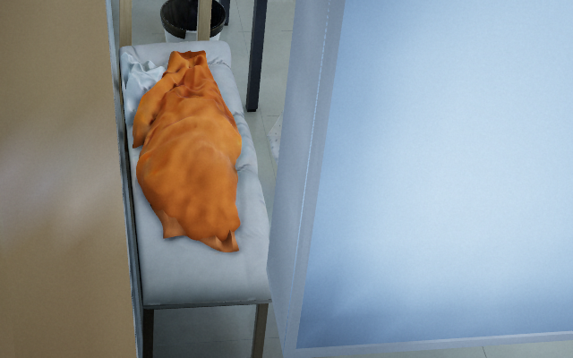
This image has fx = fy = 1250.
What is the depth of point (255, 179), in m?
4.180
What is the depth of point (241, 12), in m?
5.764
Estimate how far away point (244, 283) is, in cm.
382.6
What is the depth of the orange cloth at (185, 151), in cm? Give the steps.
Real size ≈ 33.5 cm
Edge pixels: (141, 151), (240, 151)
Size in the image = 240 − 141 = 99 px
Distance = focal length × real size / size in the image = 1250 × 33.5 / 99 = 423.0 cm
